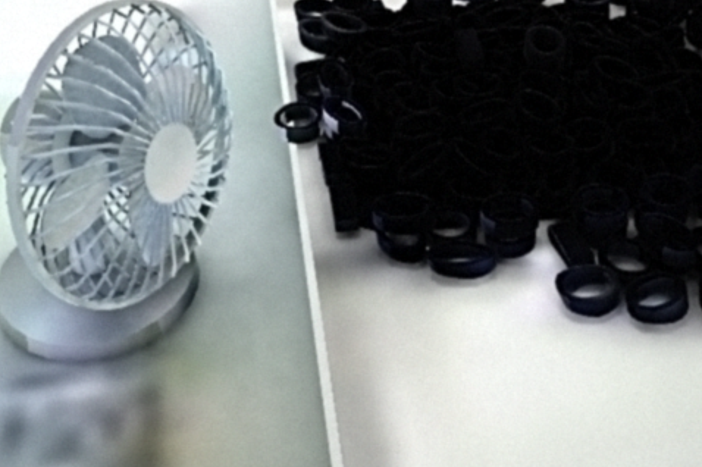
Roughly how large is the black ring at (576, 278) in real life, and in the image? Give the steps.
True size: about 3.4 cm
Edge pixels: (561, 296), (619, 285)
Size in the image = sqrt((619 - 561)^2 + (296 - 285)^2) = 59 px
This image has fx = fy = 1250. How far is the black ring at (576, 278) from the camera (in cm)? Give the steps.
Distance = focal length * true size / size in the image = 1250 * 3.4 / 59 = 72.0 cm
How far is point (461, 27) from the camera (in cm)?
92.3
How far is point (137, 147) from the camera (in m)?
0.709
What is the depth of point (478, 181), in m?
0.791
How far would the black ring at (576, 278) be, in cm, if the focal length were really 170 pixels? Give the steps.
Distance = focal length * true size / size in the image = 170 * 3.4 / 59 = 9.8 cm
